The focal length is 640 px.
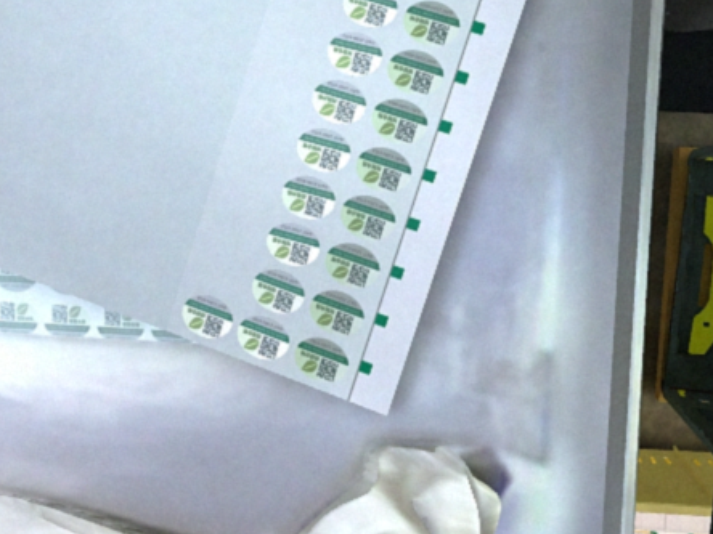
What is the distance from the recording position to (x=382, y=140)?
0.260m

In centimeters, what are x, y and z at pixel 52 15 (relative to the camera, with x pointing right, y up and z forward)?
(-13.3, 11.3, 28.7)

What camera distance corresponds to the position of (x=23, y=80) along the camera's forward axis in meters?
0.292

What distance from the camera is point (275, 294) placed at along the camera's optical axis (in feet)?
0.903

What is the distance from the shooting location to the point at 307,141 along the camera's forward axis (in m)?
0.267

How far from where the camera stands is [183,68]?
27.6 centimetres

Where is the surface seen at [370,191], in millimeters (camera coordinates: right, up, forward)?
(7, 32, 263)

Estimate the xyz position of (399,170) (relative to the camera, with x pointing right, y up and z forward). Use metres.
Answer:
(0.018, 0.040, 0.259)

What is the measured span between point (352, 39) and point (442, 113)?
4.9 centimetres

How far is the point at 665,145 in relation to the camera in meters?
0.996

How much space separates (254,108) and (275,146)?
19mm

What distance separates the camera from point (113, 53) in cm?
28.3

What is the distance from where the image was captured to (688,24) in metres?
0.889

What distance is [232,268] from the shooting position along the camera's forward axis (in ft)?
0.917
